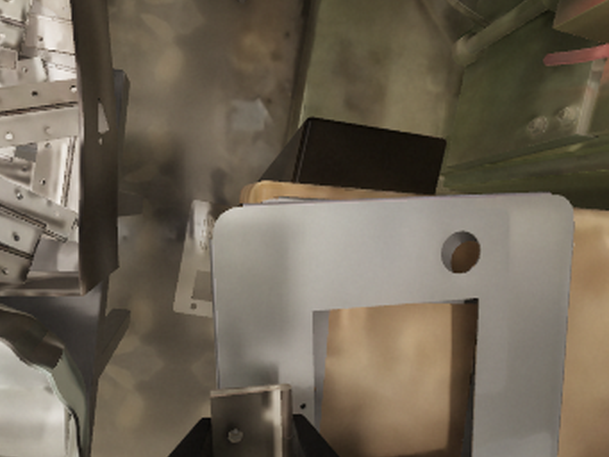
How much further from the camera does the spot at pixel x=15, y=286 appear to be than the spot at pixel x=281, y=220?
84mm

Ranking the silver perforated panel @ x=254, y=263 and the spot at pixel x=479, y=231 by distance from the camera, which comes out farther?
the spot at pixel x=479, y=231

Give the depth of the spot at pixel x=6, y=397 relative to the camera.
233mm

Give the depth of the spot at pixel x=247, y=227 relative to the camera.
131mm

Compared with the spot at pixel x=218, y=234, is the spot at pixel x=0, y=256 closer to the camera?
no

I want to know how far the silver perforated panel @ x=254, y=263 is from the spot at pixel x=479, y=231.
86mm

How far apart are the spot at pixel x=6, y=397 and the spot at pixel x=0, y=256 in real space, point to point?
100mm

